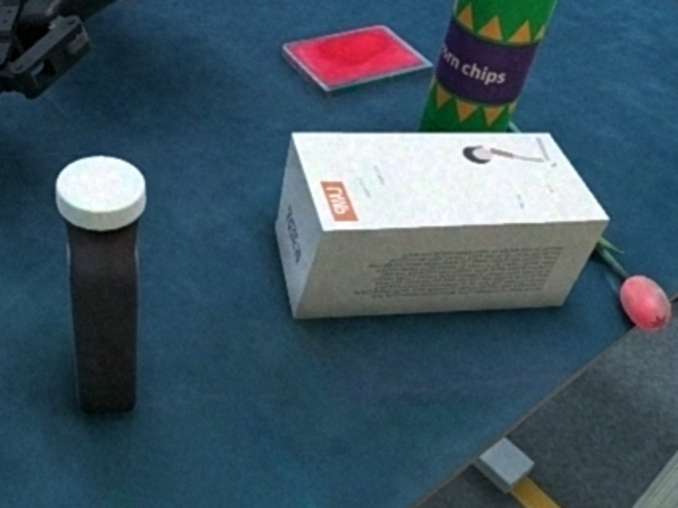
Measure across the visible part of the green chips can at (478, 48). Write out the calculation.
Actual span ≈ 6.9 cm
Edges: (444, 38), (531, 65)
Span in pixels = sqrt((531 - 444)^2 + (65 - 38)^2) = 91 px
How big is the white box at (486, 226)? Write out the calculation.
Actual span ≈ 23.2 cm
Edges: (275, 226), (605, 226)
Span in pixels = 605 - 275 = 330 px
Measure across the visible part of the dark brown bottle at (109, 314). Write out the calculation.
Actual span ≈ 3.5 cm
Edges: (71, 315), (138, 314)
Span in pixels = sqrt((138 - 71)^2 + (315 - 314)^2) = 67 px
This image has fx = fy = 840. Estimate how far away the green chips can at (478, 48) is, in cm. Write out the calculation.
Distance = focal length * actual span / span in pixels = 840 * 6.9 / 91 = 63.7 cm
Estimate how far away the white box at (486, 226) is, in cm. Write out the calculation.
Distance = focal length * actual span / span in pixels = 840 * 23.2 / 330 = 59.1 cm
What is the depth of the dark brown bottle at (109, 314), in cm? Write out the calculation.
Distance = focal length * actual span / span in pixels = 840 * 3.5 / 67 = 43.9 cm
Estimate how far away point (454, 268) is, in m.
0.581
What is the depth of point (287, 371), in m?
0.562
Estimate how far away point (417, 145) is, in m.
0.607
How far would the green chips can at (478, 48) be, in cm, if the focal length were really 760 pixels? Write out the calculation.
Distance = focal length * actual span / span in pixels = 760 * 6.9 / 91 = 57.6 cm
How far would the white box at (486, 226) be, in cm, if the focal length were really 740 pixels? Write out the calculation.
Distance = focal length * actual span / span in pixels = 740 * 23.2 / 330 = 52.0 cm
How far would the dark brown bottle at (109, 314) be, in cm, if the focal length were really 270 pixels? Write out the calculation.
Distance = focal length * actual span / span in pixels = 270 * 3.5 / 67 = 14.1 cm
